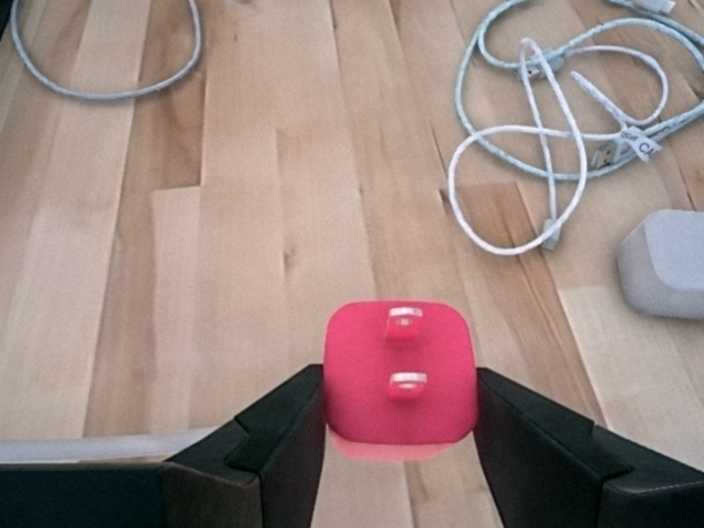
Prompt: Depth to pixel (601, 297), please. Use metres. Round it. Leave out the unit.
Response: 0.23

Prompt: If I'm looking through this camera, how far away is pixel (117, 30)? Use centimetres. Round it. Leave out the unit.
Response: 34

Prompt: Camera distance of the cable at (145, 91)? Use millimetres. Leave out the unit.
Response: 297

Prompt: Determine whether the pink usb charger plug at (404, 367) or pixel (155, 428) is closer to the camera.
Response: pink usb charger plug at (404, 367)

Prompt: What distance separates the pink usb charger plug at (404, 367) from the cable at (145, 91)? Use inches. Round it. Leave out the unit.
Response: 11

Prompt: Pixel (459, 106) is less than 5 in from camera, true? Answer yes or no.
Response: No

